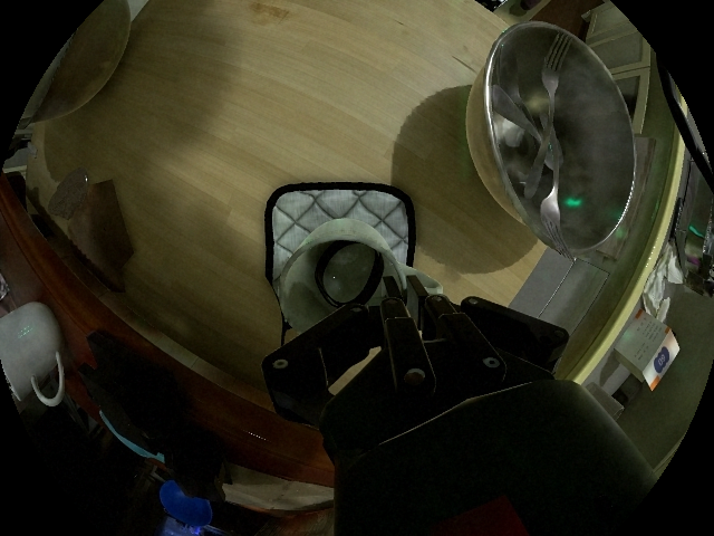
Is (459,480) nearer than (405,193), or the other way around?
(459,480)

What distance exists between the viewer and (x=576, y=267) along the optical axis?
0.566 metres

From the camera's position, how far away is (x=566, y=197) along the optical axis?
0.744ft

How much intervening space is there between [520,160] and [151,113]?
1.565 ft

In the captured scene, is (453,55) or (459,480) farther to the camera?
(453,55)

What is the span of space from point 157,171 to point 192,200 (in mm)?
73

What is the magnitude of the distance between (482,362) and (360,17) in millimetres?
339

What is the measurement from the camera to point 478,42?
19.7 centimetres

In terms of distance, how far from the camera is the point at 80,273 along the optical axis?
1.006 feet

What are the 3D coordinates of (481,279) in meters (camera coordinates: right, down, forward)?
(0.158, 0.015, 0.297)

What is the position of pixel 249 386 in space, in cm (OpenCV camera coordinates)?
(-19.9, 21.9, 40.4)

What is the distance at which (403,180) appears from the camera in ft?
0.842

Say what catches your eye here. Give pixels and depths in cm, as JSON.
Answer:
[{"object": "black block", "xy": [156, 400], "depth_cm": 13.8}, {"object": "metal utensil", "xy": [505, 105], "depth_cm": 14.2}, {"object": "fork", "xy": [553, 225], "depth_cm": 17.9}, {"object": "brown napkin", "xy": [92, 219], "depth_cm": 24.8}]

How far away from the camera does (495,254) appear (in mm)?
286

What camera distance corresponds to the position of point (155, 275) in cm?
28.5

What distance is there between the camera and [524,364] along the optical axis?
7.3cm

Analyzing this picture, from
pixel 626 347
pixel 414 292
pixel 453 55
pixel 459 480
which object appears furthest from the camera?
pixel 626 347
